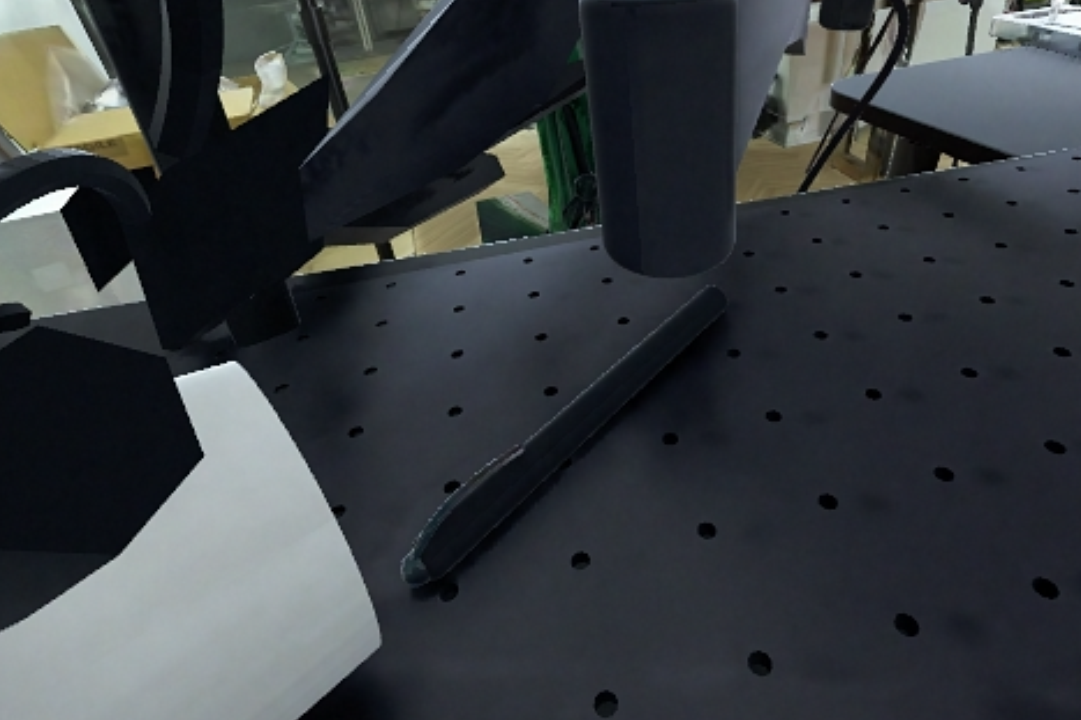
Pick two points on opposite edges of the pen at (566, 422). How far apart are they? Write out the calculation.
True size: about 12.8 cm
Edge pixels: (403, 578), (713, 284)
Apparent size = sqrt((713 - 403)^2 + (578 - 284)^2) = 427 px
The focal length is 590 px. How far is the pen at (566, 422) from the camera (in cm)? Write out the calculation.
Depth = focal length * true size / apparent size = 590 * 12.8 / 427 = 17.7 cm
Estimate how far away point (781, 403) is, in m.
0.172
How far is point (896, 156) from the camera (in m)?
0.530
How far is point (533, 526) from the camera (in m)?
0.145
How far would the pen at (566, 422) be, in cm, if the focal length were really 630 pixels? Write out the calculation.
Depth = focal length * true size / apparent size = 630 * 12.8 / 427 = 18.9 cm
